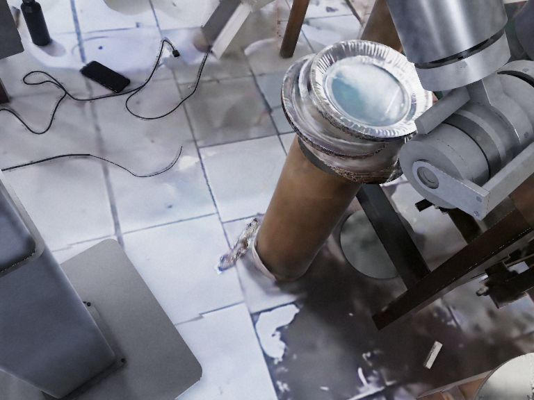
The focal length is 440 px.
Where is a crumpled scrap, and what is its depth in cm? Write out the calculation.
Pixel: (227, 262)
Opposite edges: (217, 274), (255, 227)
Apparent size = √((255 − 217)² + (274 − 227)²) = 60 px
Physical size ≈ 19.9 cm
Distance from the camera = focal length × physical size ÷ apparent size = 440 × 19.9 ÷ 60 = 145.9 cm
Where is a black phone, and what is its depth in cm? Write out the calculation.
Pixel: (114, 82)
Opposite edges: (86, 66), (125, 87)
Apparent size = √((125 − 86)² + (87 − 66)²) = 44 px
Physical size ≈ 17.0 cm
Distance from the camera = focal length × physical size ÷ apparent size = 440 × 17.0 ÷ 44 = 170.0 cm
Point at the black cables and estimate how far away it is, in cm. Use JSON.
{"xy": [176, 54], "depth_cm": 174.7}
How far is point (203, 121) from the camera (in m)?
1.62
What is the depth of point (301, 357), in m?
1.25
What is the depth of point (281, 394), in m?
1.19
